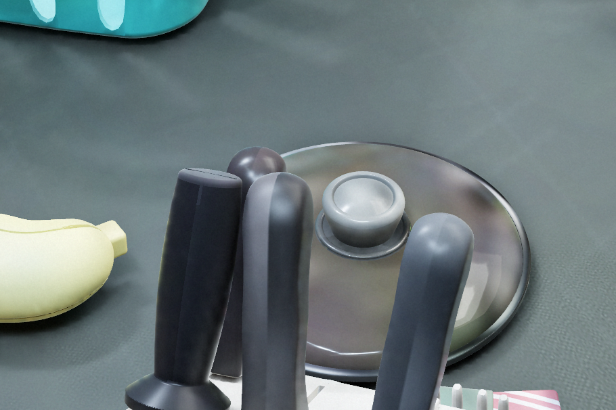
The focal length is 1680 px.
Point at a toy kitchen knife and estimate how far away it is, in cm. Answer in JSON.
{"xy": [278, 360], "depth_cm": 36.0}
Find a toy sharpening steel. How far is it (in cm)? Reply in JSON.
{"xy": [205, 246], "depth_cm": 35.8}
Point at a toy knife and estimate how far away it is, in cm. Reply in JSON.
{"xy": [422, 343], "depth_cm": 34.9}
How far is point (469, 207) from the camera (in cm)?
59.4
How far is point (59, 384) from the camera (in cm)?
54.9
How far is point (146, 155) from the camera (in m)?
0.637
